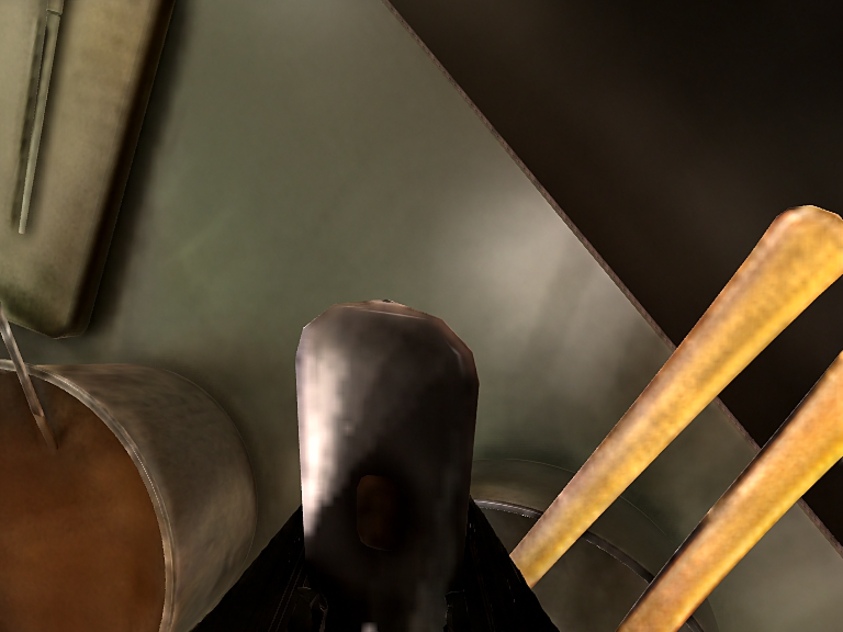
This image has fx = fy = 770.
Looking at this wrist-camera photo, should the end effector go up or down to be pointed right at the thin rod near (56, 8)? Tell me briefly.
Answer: Up, in its own frame.
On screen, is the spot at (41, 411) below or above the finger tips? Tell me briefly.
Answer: The spot at (41, 411) appears above the finger tips in the image.
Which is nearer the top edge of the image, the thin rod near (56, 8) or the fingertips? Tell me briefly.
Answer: The thin rod near (56, 8) is closer to the top edge than the fingertips.
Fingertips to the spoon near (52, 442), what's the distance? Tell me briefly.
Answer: I'd put it at 27.8 centimetres.
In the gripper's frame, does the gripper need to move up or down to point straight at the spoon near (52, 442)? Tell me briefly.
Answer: Move the gripper down.
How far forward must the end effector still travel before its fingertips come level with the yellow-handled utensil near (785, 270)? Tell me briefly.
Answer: Roughly 8.7 centimetres ahead of the tips.
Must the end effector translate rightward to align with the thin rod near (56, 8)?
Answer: No
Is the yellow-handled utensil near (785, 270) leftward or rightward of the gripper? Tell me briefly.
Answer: For the yellow-handled utensil near (785, 270), it's right.
